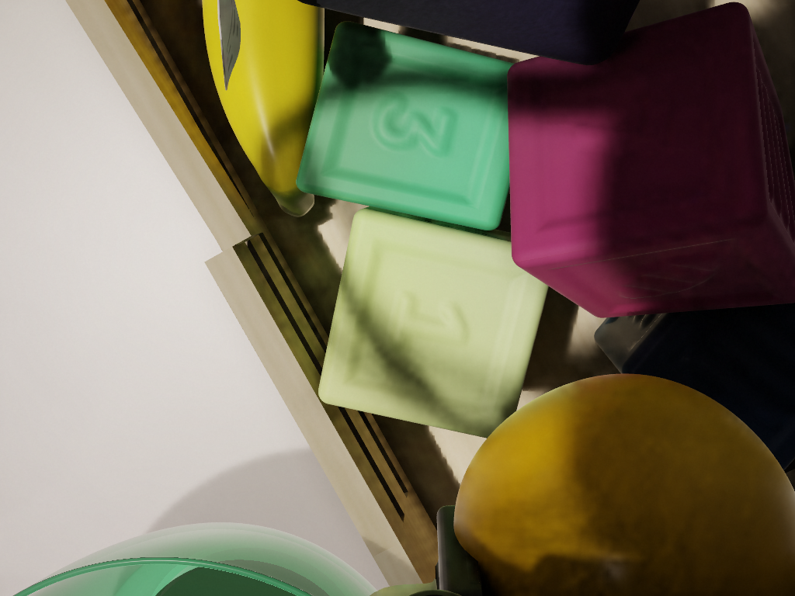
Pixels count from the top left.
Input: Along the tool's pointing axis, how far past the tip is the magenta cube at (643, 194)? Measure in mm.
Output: 17 millimetres
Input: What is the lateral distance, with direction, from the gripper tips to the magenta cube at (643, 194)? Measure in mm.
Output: right 8 millimetres
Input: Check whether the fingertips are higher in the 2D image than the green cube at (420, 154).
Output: no
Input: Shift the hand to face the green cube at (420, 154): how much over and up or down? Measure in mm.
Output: left 40 millimetres; up 78 millimetres
